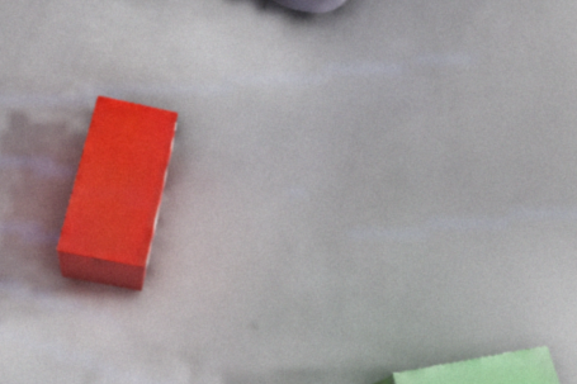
[INFO] the red rectangular block seen at (x=122, y=202) aperture needed (centimeters): 3.0
[INFO] the red rectangular block seen at (x=122, y=202) longest dimension (centimeters): 6.4
[INFO] lens-to-red rectangular block seen at (x=122, y=202) distance (centimeters): 25.1
